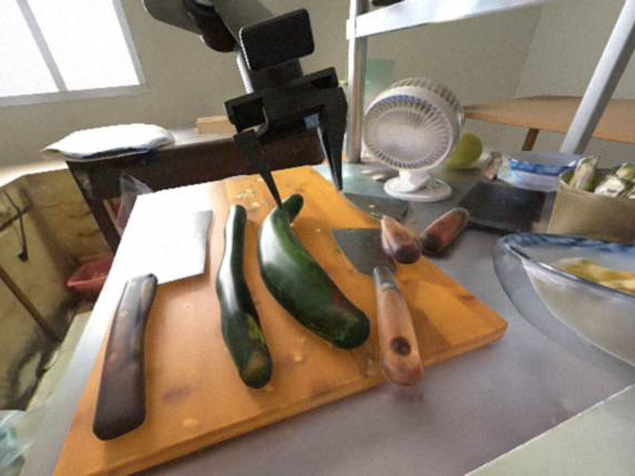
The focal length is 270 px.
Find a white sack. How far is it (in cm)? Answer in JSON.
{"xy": [143, 139], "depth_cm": 107.9}
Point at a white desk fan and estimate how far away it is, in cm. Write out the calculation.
Pixel: (419, 126)
Edges: (361, 128), (456, 147)
Size in the image = sqrt((456 - 361)^2 + (147 - 128)^2) = 97 px
Real size: about 14.9 cm
Depth = focal length * real size / size in the image = 270 * 14.9 / 97 = 41.5 cm
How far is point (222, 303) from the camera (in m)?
0.240
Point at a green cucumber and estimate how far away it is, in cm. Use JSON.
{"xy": [256, 353], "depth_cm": 19.3}
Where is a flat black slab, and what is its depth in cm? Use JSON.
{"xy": [475, 207], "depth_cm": 42.0}
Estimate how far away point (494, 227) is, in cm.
36.9
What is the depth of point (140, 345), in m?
0.212
